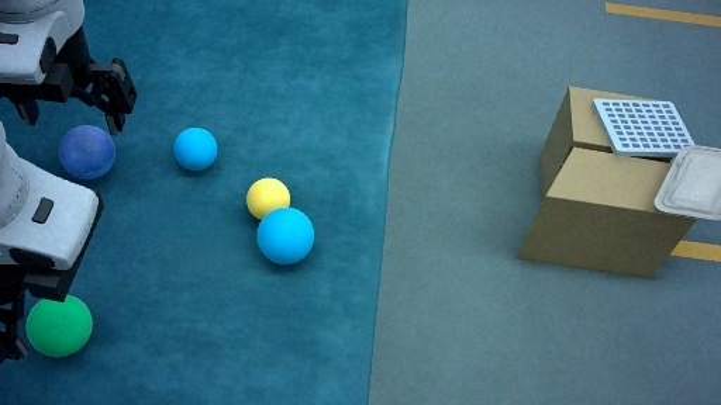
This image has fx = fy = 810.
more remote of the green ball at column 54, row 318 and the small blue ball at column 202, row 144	the small blue ball
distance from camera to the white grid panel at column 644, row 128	164.8 centimetres
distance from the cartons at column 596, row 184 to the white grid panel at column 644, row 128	17.7 centimetres
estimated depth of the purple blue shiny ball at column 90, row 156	91.8 centimetres
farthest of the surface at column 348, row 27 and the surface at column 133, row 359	the surface at column 348, row 27
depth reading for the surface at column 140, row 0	112.8 centimetres
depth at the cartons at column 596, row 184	158.2 centimetres
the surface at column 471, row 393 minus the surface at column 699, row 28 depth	-60.9 centimetres
